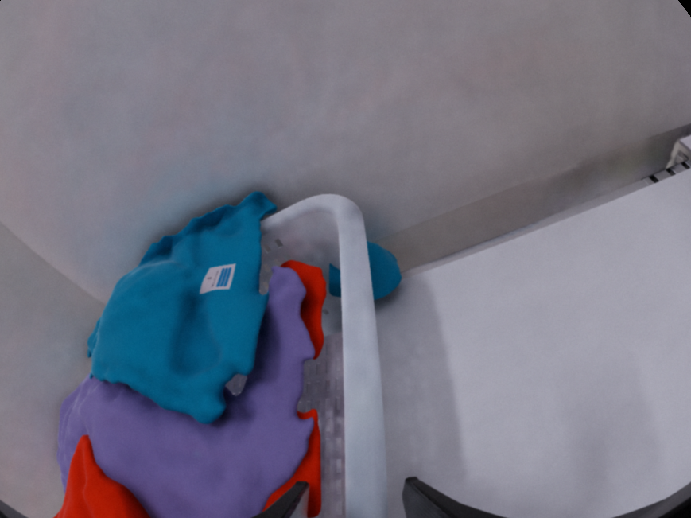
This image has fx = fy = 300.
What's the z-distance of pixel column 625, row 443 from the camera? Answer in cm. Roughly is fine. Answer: 9
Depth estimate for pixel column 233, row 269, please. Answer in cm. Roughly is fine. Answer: 18
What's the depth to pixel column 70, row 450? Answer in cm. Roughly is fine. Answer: 13
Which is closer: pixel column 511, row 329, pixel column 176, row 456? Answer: pixel column 176, row 456
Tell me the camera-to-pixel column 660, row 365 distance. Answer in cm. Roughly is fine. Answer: 10
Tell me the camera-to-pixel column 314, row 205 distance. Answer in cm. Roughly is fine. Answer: 19
